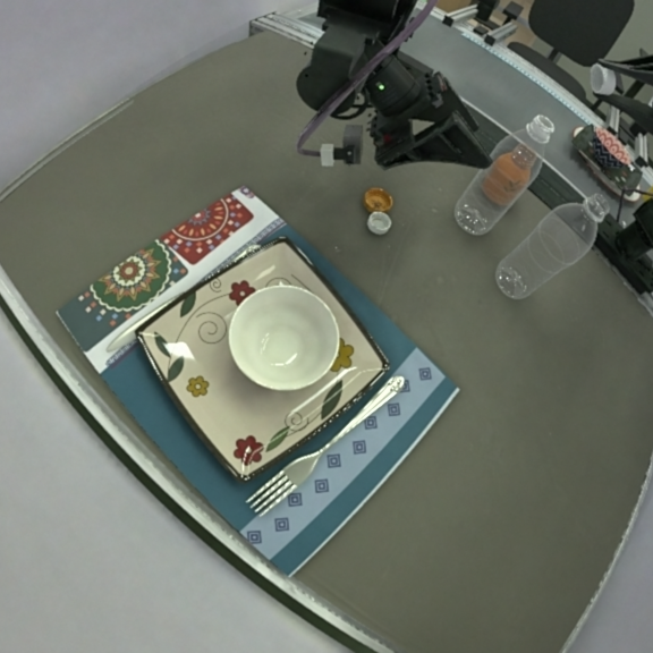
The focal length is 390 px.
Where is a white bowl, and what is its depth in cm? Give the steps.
Location: (273, 322)
Edges: (229, 338), (338, 338)
Size in the image = 338 - 229 = 109 px
True size ≈ 11.1 cm
Distance from the camera = focal length * true size / size in the image = 390 * 11.1 / 109 = 39.7 cm
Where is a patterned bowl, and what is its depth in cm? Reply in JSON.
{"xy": [611, 158], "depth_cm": 58.9}
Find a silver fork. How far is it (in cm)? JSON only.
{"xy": [300, 475], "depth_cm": 39.7}
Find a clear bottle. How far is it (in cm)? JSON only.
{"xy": [503, 184], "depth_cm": 42.9}
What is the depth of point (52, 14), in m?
0.378
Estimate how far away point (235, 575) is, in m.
0.392
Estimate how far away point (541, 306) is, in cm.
51.3
